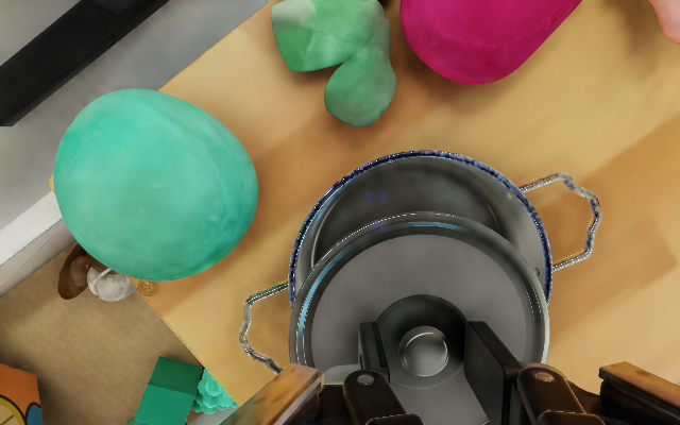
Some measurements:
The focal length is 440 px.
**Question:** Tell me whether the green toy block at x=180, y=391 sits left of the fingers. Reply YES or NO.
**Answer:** YES.

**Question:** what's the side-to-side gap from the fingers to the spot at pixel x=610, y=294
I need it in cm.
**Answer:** 9.5 cm to the right.

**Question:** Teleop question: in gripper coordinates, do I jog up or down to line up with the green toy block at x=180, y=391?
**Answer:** Down.

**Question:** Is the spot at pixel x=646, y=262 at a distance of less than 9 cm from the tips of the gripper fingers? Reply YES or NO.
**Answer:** NO.

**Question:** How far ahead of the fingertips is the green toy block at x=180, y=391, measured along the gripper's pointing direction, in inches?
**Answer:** 4.4 in.

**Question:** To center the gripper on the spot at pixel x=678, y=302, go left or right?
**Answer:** Right.

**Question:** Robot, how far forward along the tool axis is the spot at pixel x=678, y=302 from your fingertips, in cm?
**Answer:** 3.8 cm.

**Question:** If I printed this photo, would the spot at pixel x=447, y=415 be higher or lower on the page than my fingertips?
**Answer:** Lower.

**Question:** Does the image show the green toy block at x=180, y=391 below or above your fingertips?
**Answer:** Below.

